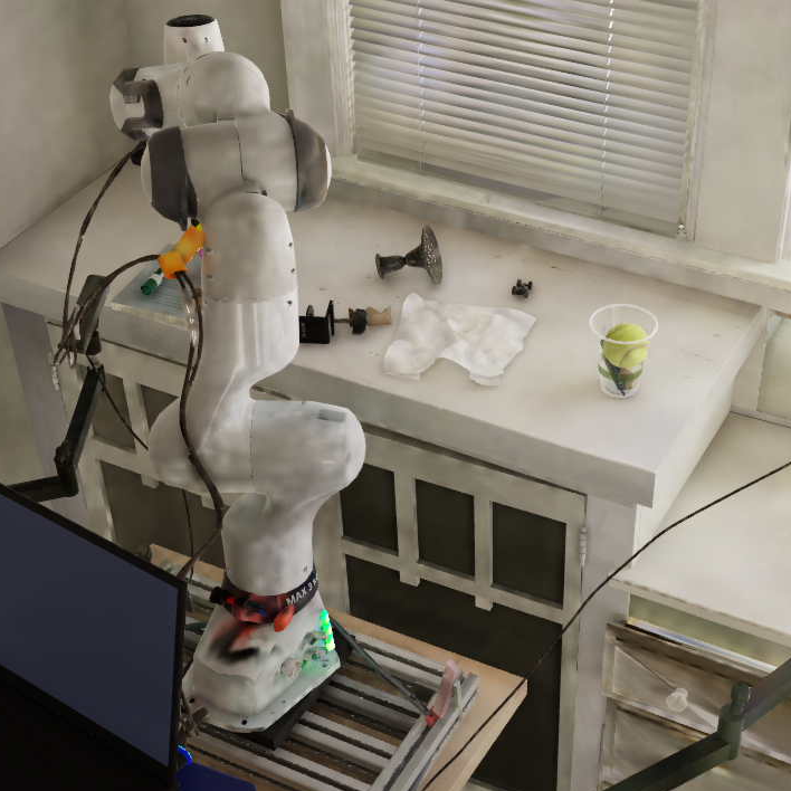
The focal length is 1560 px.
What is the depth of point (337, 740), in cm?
194.9
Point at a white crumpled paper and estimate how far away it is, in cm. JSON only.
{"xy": [467, 341], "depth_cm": 228.7}
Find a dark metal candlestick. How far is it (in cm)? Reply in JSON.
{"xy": [419, 261], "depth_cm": 240.2}
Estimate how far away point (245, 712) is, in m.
1.95
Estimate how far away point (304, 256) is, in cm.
250.0
